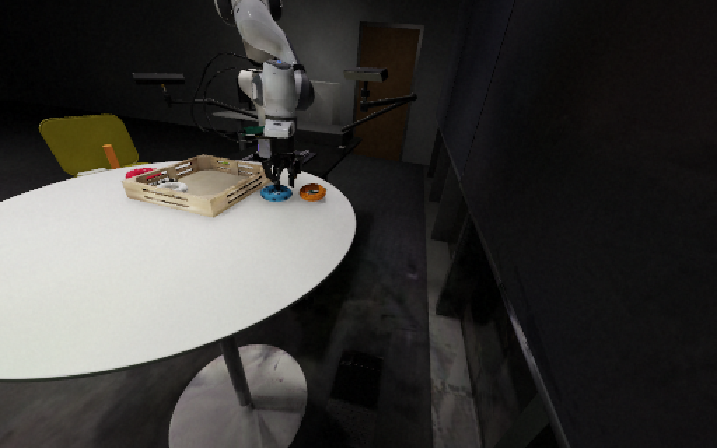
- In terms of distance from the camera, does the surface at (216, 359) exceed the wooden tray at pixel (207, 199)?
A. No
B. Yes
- B
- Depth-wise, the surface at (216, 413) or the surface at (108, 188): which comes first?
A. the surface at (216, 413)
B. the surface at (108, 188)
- B
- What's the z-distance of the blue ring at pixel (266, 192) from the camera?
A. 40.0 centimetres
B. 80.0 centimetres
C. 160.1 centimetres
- B
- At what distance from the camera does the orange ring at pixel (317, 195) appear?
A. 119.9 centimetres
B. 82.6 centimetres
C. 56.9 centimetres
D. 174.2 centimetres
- B
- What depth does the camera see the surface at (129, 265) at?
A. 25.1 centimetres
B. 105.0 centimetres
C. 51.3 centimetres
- C
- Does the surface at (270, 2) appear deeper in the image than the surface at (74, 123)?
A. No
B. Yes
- A
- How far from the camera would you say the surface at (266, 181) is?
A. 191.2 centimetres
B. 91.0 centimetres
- B
